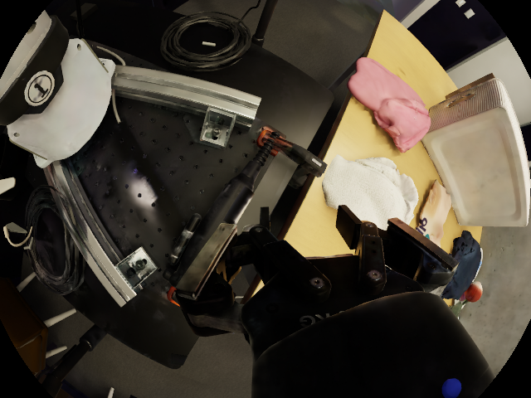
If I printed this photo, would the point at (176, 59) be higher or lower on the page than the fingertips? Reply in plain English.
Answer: The point at (176, 59) is higher in the photo.
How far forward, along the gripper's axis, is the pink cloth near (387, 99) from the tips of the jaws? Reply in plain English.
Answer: Depth-wise, along the approach, the pink cloth near (387, 99) lies in front of the fingers by 23.0 cm.
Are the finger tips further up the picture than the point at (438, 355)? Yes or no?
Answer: Yes.
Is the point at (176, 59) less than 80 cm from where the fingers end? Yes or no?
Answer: yes
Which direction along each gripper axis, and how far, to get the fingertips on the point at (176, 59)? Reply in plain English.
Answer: In the end effector's own frame, reaching the point at (176, 59) takes a move of 18.4 cm to the left, 20.4 cm up and 16.9 cm forward.
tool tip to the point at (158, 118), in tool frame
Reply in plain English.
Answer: Getting the fingertips onto the point at (158, 118) requires moving 19.4 cm to the left, 9.6 cm up and 12.4 cm forward.
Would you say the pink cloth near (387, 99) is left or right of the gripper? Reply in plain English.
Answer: Measured against the claw, the pink cloth near (387, 99) lies right.
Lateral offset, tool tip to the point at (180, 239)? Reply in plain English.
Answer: Seen from the wrist camera, the point at (180, 239) is offset from the fingertips by 13.4 cm to the left.
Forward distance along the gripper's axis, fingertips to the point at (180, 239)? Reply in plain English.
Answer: Projected onto the approach axis, the distance from the fingertips to the point at (180, 239) comes to 3.4 cm.
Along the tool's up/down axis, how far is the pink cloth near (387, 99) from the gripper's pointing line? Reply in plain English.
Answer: The end-effector-frame vertical offset from the gripper line to the pink cloth near (387, 99) comes out to 15.3 cm up.
